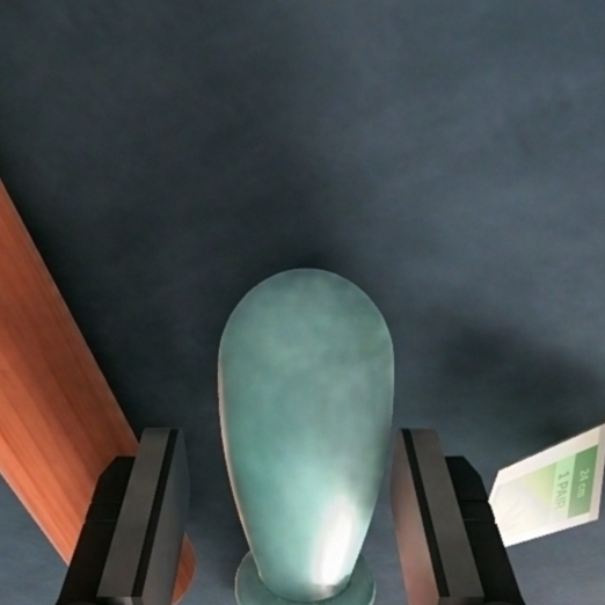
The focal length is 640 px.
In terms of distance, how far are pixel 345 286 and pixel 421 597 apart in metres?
0.052

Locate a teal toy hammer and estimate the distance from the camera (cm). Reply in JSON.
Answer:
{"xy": [297, 488], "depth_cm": 10.5}

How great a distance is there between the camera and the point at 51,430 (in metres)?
0.111

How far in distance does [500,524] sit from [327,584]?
45 millimetres

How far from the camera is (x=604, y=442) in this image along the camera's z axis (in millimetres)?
138

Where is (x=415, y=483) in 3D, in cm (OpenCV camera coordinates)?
(1.9, 3.1, 10.9)

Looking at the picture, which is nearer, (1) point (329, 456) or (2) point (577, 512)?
(1) point (329, 456)

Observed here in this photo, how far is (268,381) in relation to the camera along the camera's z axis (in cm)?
10.0

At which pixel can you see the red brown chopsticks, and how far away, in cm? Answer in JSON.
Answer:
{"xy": [568, 491], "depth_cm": 14.2}

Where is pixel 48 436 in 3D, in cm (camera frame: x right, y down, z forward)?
(-4.5, 2.4, 11.1)

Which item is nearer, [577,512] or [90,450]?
[90,450]

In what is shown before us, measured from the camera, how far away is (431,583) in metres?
0.096

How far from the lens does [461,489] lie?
113mm

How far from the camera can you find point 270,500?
0.108 m

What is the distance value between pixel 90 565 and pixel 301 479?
0.036 meters

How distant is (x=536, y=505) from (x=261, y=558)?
64 millimetres

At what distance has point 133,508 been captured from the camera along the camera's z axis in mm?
104

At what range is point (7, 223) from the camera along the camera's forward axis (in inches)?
3.92
